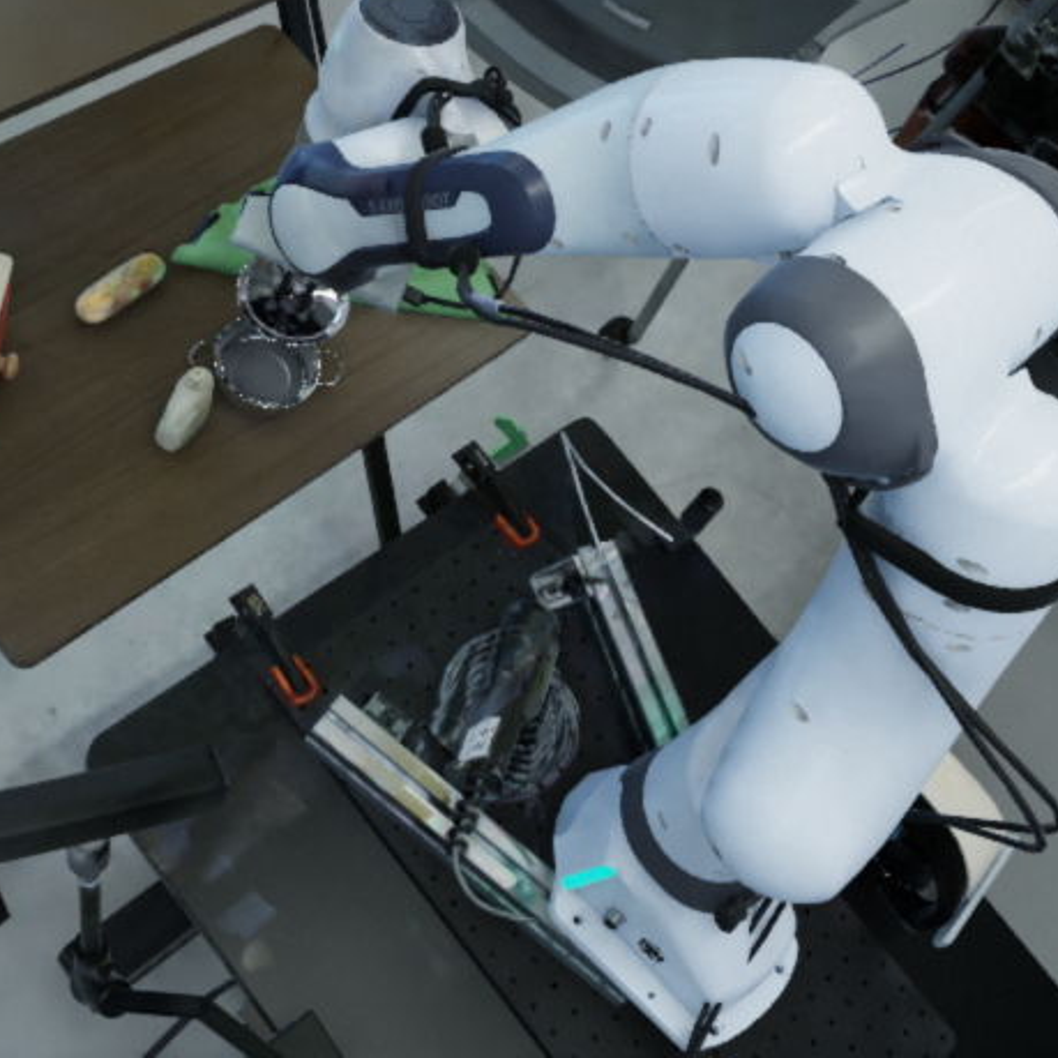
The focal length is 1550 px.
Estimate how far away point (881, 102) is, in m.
3.001
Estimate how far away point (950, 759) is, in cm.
128.2
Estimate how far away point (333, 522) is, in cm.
220.9
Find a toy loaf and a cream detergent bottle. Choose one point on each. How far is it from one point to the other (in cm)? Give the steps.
Toy loaf: at (109, 289), depth ≈ 142.9 cm
Cream detergent bottle: at (174, 436), depth ≈ 136.9 cm
Difference across the image ≈ 15.1 cm
Depth difference = 142.9 - 136.9 = 6.0 cm
Straight-line distance = √(difference across the image² + depth difference²) = √(15.1² + 6.0²) = 16.2 cm
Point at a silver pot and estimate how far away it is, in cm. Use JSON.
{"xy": [238, 365], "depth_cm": 145.7}
